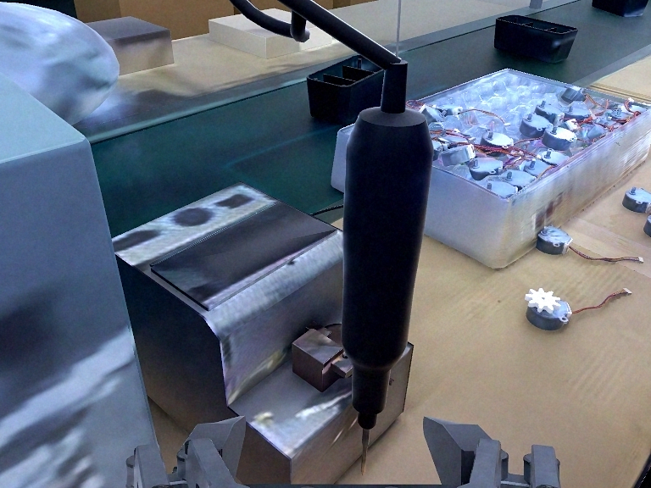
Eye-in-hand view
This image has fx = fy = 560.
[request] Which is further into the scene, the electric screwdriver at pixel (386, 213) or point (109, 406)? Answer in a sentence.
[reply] I'd go with point (109, 406).
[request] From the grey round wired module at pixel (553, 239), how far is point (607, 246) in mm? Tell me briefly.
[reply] approx 78 millimetres
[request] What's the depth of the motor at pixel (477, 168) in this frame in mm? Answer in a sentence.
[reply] It's about 671 millimetres away.
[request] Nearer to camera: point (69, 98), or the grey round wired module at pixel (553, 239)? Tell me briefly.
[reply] Should be the grey round wired module at pixel (553, 239).
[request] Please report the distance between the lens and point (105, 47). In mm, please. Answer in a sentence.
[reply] That's 1014 millimetres.
